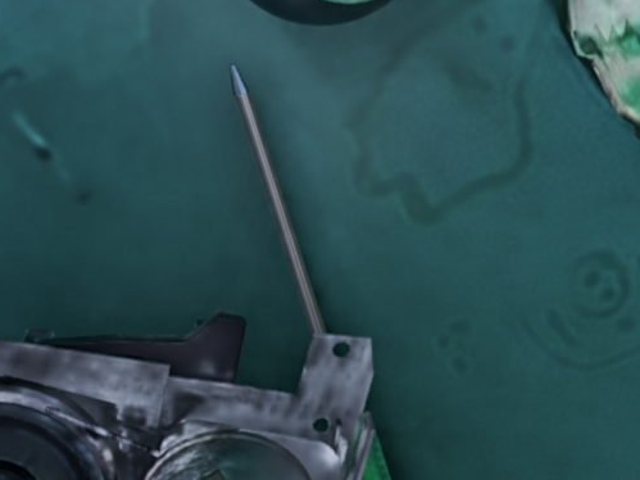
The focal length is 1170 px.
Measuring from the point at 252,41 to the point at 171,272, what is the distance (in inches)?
2.07

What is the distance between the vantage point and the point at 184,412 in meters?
0.204

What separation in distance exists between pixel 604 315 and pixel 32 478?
5.29 inches

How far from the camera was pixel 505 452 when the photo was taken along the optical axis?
0.904 feet

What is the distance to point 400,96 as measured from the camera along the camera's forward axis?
24.7 centimetres

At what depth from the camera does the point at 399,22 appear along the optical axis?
0.242 m

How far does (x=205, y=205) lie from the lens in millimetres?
250

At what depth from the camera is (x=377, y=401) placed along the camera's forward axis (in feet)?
0.880

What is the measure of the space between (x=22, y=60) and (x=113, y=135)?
2.4 centimetres

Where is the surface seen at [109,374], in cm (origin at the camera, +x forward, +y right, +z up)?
(19.7, -3.6, -2.3)

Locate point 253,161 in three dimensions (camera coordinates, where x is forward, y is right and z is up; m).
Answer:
(0.248, -0.014, 0.017)

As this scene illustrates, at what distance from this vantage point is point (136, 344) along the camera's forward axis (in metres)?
0.202

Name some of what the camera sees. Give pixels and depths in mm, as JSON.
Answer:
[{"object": "green handled screwdriver", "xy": [299, 266], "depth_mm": 248}]

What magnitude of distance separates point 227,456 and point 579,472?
0.396 feet

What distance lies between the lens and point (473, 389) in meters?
0.270
